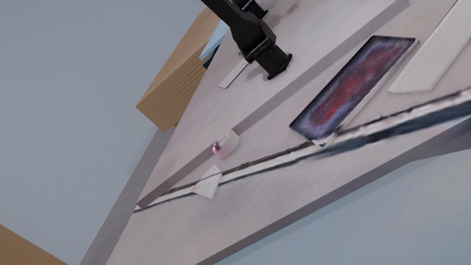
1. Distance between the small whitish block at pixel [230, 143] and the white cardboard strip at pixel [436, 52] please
Roughly 54.7 cm.
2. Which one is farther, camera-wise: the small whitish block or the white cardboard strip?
That's the small whitish block.
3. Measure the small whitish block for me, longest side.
Looks like 6.9 cm.
